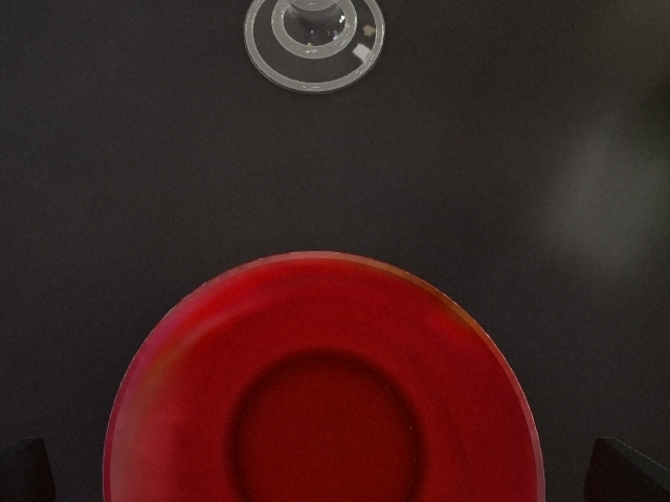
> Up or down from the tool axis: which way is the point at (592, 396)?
down
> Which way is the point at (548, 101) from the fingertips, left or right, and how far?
right: 8.2 cm
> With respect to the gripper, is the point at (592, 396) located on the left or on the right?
right
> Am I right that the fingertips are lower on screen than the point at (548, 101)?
yep
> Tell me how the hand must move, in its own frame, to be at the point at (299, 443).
left: 0.8 cm, down: 4.9 cm and forward: 5.7 cm
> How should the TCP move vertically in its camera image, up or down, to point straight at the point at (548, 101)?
up
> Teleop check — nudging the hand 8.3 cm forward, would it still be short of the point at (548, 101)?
yep
